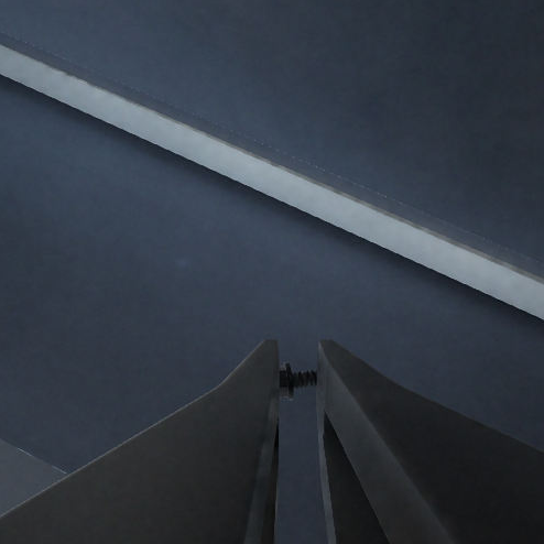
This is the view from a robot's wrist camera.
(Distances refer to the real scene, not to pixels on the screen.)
straight-line distance the spot at pixel (78, 2) to the spot at pixel (441, 254)	11.5 centimeters
the black screw @ (297, 379) camera range	10.8 centimeters
distance to the spot at pixel (542, 46) minus distance to the spot at pixel (454, 491)	2.6 centimeters
which farther the spot at pixel (78, 2) vs the spot at pixel (47, 82)	the spot at pixel (47, 82)
the spot at pixel (164, 173) / the black screw @ (297, 379) distance	11.0 centimeters
depth at the spot at pixel (316, 522)	17.0 centimeters
